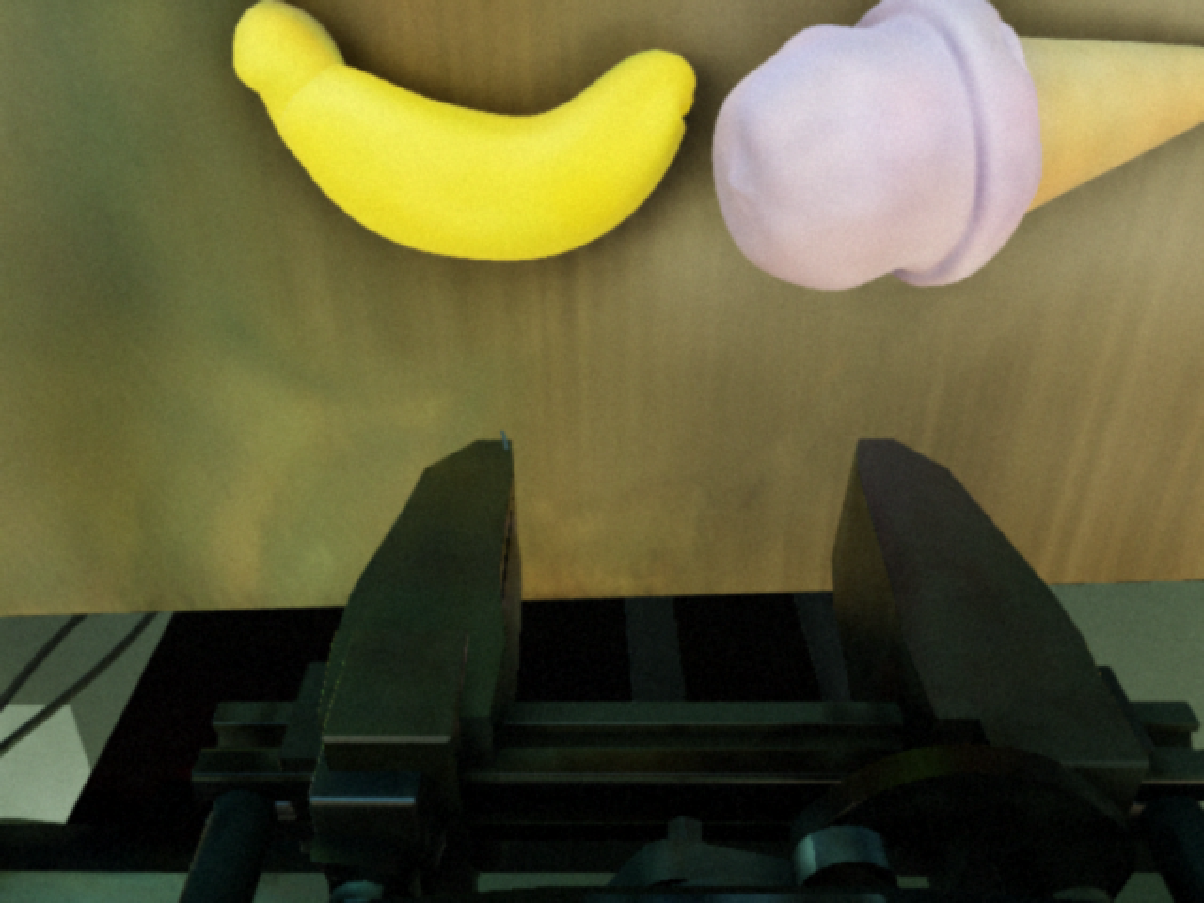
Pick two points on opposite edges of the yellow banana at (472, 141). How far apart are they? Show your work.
Actual size ≈ 5.9 cm
Endpoints: (271, 116), (667, 167)
Apparent size = √((667 - 271)² + (167 - 116)²) = 399 px
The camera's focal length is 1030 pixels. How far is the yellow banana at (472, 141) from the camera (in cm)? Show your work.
Depth = focal length × actual size / apparent size = 1030 × 5.9 / 399 = 15.2 cm
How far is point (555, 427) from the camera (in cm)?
19.9
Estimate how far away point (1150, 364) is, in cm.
19.6
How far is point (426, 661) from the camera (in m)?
0.097
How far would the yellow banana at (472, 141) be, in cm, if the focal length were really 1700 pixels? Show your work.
Depth = focal length × actual size / apparent size = 1700 × 5.9 / 399 = 25.1 cm
